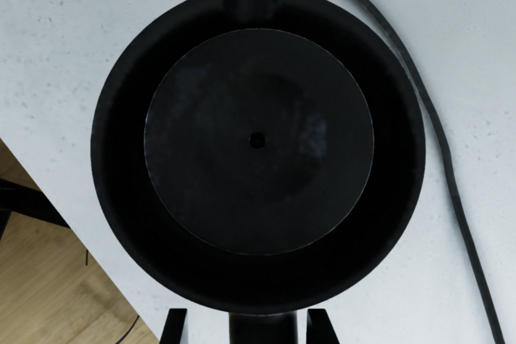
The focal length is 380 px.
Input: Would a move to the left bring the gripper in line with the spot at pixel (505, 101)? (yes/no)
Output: no
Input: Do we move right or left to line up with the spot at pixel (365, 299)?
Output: right
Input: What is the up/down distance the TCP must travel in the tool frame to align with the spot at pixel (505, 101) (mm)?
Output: 84 up
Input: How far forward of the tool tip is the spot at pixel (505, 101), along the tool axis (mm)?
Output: 189
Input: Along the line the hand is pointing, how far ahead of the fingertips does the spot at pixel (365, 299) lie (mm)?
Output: 143
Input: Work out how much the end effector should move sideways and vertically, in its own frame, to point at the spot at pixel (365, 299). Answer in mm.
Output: 99 right, 72 down
